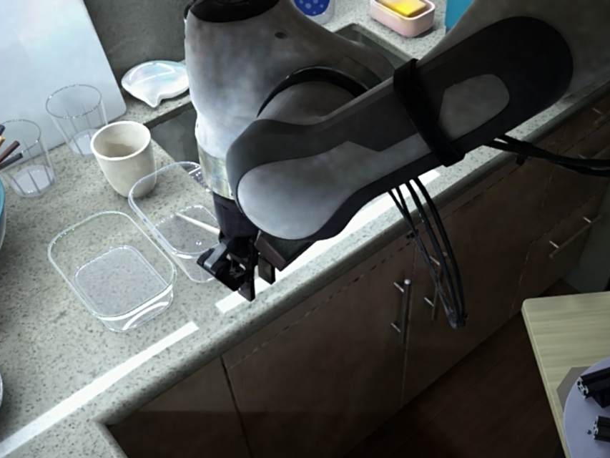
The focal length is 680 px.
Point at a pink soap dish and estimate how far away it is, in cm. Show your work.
Position in the image: (378, 13)
Opposite edges: (374, 18), (434, 18)
Span in the image = 434 - 374 = 60 px
Physical span: about 12.7 cm
Depth = focal length * physical span / span in the image = 680 * 12.7 / 60 = 143.9 cm
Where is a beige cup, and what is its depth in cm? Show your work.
Position in the image: (118, 159)
Opposite edges: (102, 169), (151, 143)
Span in the image = sqrt((151 - 102)^2 + (169 - 143)^2) = 55 px
Physical span: about 8.7 cm
Depth = focal length * physical span / span in the image = 680 * 8.7 / 55 = 107.6 cm
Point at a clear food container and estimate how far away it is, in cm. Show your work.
Position in the image: (126, 272)
Opposite edges: (78, 298), (152, 240)
Span in the image = sqrt((152 - 78)^2 + (298 - 240)^2) = 94 px
Physical span: about 12.9 cm
Depth = focal length * physical span / span in the image = 680 * 12.9 / 94 = 93.3 cm
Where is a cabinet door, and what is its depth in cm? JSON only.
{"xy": [308, 366], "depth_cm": 122.5}
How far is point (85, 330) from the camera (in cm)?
95.7
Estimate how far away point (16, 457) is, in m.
0.839
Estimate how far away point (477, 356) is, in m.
1.937
